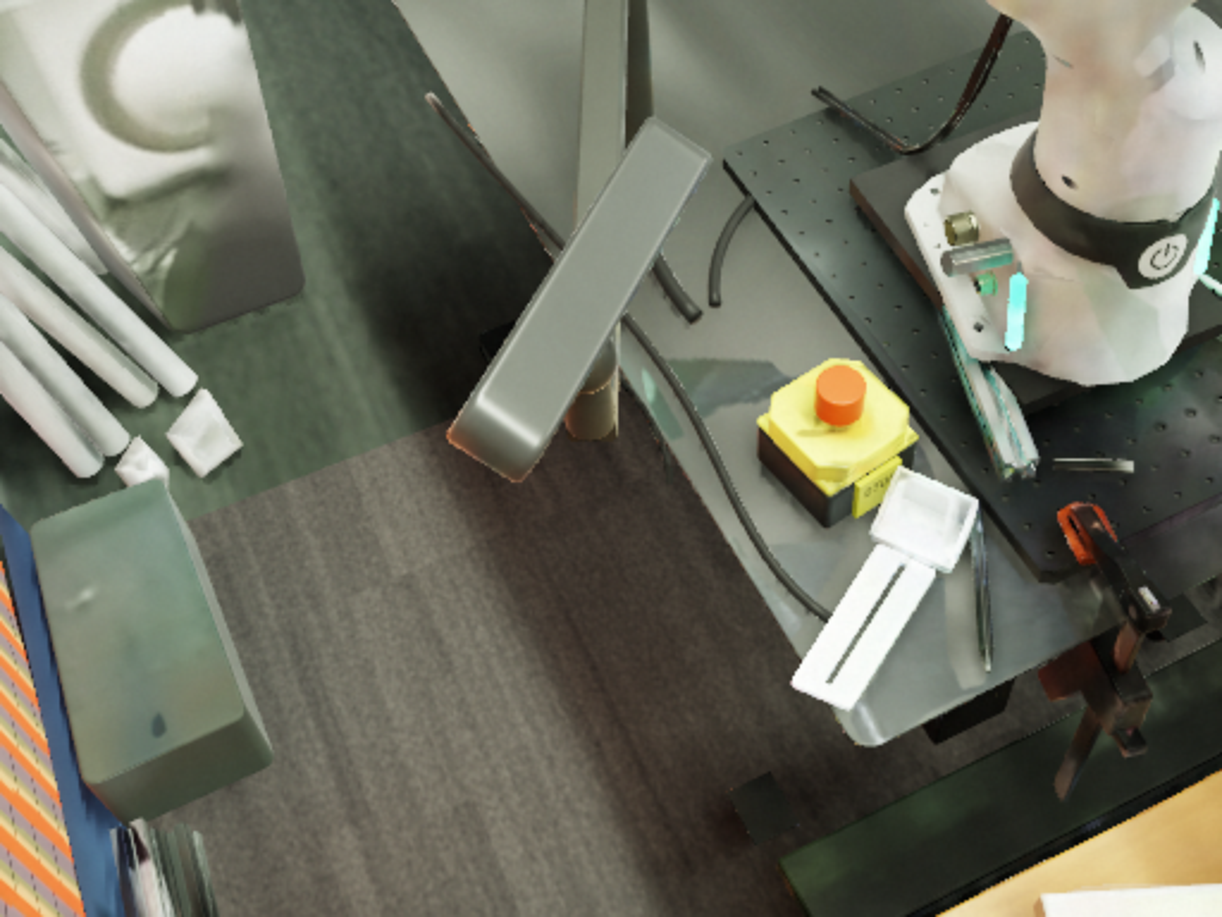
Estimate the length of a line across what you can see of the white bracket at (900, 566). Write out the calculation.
Actual span: about 16.4 cm
Edge pixels: (832, 704), (941, 485)
Apparent span = sqrt((941 - 832)^2 + (704 - 485)^2) = 245 px
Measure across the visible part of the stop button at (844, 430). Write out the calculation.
Actual span: about 9.7 cm
Edge pixels: (785, 488), (889, 389)
Apparent span = sqrt((889 - 785)^2 + (488 - 389)^2) = 144 px
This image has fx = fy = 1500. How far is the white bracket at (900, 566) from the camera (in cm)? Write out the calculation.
Depth = focal length * actual span / apparent span = 1500 * 16.4 / 245 = 100.4 cm
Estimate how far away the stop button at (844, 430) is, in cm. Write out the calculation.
Depth = focal length * actual span / apparent span = 1500 * 9.7 / 144 = 101.0 cm
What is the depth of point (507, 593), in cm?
183.6
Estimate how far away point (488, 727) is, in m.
1.734
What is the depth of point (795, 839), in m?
1.631
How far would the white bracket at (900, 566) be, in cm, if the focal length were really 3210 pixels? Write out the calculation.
Depth = focal length * actual span / apparent span = 3210 * 16.4 / 245 = 214.9 cm
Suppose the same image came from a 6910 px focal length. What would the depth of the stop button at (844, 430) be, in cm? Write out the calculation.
Depth = focal length * actual span / apparent span = 6910 * 9.7 / 144 = 465.5 cm
